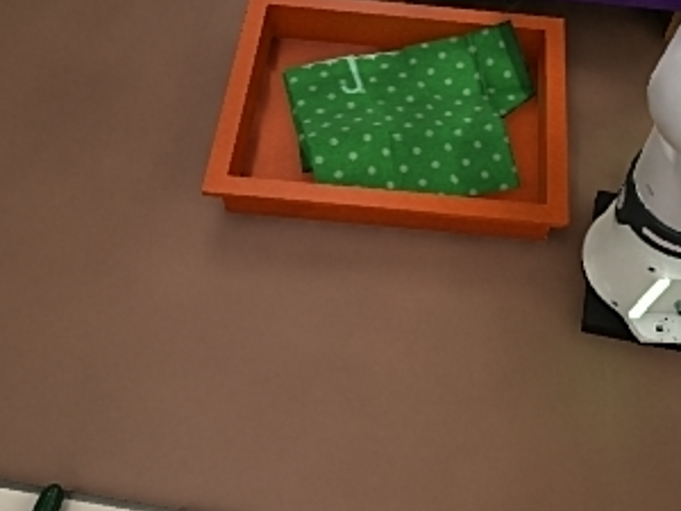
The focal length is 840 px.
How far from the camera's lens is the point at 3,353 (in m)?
0.849

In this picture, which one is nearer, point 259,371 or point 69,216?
point 259,371

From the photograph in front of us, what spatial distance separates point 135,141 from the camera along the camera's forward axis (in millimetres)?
975

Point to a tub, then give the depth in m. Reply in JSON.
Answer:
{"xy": [248, 148], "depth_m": 0.961}

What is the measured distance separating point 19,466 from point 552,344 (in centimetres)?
51.4

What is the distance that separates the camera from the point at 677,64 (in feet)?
1.659

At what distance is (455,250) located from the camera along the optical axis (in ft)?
2.923

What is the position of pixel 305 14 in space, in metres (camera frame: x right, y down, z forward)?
(-0.040, -0.287, 1.006)

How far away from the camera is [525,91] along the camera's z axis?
984 mm

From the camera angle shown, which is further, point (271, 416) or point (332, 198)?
point (332, 198)

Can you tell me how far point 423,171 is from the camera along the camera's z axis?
914mm

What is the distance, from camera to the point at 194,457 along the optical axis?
2.590 ft

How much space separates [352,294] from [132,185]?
0.277 meters

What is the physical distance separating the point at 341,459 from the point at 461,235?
0.275m

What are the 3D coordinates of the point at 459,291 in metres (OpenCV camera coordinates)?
(0.125, 0.038, 0.866)

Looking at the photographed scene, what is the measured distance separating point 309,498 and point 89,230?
1.222ft

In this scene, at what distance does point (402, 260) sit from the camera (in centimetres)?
88.7
